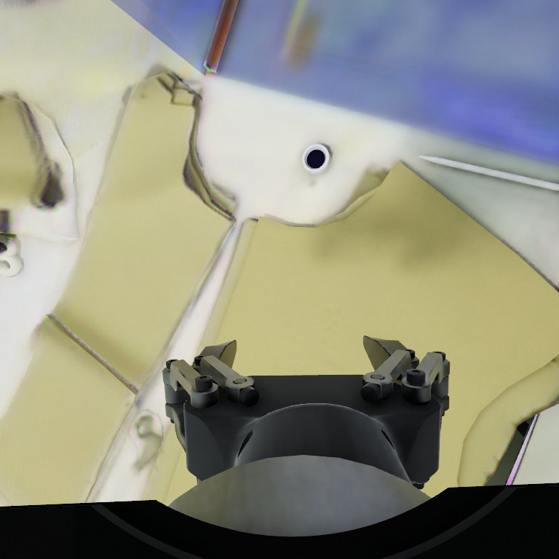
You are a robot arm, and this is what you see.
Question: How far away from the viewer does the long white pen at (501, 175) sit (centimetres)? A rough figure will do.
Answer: 32

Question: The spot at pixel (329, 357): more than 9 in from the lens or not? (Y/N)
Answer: Y

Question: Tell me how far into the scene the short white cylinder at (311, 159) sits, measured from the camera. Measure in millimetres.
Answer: 377

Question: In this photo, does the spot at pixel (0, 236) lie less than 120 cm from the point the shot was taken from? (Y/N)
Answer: Y

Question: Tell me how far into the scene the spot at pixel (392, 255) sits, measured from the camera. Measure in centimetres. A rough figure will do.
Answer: 35

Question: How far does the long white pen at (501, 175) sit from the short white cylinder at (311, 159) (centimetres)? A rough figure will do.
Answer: 19

